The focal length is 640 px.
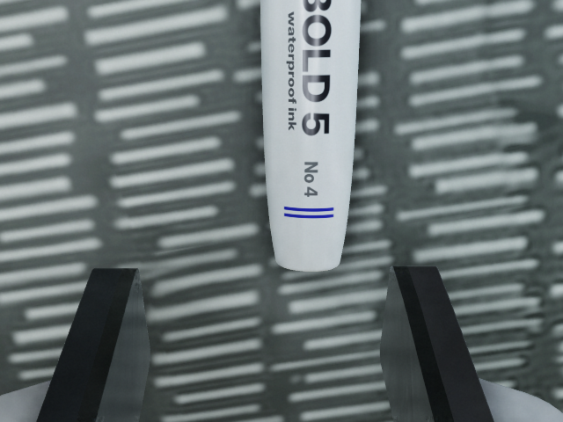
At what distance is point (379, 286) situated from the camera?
156 millimetres

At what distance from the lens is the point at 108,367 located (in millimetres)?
86

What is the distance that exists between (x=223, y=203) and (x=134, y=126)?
0.089 ft

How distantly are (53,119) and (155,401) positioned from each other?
0.08m

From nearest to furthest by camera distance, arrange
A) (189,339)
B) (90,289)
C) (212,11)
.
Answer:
(90,289)
(212,11)
(189,339)

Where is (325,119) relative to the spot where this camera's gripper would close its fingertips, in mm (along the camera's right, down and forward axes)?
(12, -36, 18)

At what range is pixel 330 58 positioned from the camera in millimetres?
128

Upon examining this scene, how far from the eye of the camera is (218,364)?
162 millimetres

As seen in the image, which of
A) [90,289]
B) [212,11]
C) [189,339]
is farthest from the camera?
[189,339]

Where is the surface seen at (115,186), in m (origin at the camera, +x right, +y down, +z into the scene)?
(-0.039, -0.006, 0.149)

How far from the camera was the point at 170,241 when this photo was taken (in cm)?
15.3

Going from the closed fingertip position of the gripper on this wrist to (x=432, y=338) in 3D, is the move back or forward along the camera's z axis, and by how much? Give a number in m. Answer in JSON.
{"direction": "back", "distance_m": 0.023}

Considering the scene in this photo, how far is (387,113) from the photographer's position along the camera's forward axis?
0.14m

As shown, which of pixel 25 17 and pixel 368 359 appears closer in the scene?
pixel 25 17

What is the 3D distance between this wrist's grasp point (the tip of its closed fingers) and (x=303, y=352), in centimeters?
5.1

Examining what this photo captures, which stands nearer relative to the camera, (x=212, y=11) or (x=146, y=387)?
(x=212, y=11)

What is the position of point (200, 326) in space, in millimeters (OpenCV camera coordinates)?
(-20, 29, 159)

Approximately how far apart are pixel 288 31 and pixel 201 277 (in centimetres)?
6.3

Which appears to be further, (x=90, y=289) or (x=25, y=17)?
(x=25, y=17)

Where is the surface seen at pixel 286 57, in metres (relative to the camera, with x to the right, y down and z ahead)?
(0.001, -0.031, 0.129)

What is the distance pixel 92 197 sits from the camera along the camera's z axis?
0.493 feet

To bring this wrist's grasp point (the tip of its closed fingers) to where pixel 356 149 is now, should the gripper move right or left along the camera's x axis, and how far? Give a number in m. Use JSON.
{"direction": "right", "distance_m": 0.020}

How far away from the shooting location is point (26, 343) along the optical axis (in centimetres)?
16.1

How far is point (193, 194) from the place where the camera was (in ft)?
0.49

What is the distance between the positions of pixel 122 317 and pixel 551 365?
0.12 m
